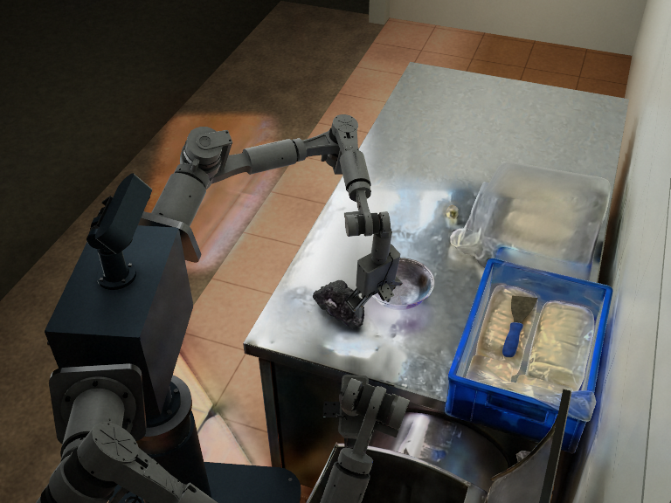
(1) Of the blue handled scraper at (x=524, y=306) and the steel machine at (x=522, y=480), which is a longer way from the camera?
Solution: blue handled scraper
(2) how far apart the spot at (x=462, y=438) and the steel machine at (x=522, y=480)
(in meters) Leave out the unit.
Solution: 0.28
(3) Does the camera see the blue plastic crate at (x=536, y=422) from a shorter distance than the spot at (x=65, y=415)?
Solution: no
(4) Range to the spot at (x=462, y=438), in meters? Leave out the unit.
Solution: 1.83
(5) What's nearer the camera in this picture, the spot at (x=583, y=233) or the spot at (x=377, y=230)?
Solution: spot at (x=377, y=230)
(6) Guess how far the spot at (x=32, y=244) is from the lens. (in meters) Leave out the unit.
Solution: 3.36
